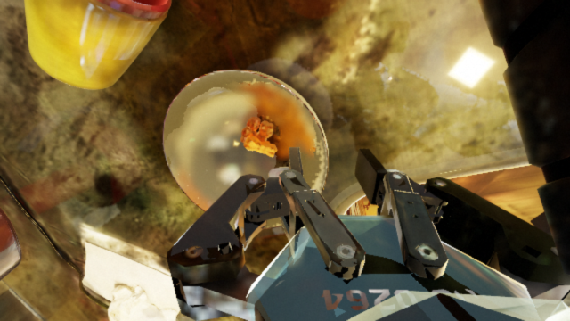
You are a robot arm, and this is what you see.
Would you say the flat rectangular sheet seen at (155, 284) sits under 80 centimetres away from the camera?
yep

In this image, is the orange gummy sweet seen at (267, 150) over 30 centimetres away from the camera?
nope

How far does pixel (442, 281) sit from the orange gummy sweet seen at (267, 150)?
approx. 16.0 centimetres

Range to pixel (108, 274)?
approx. 37.3 centimetres

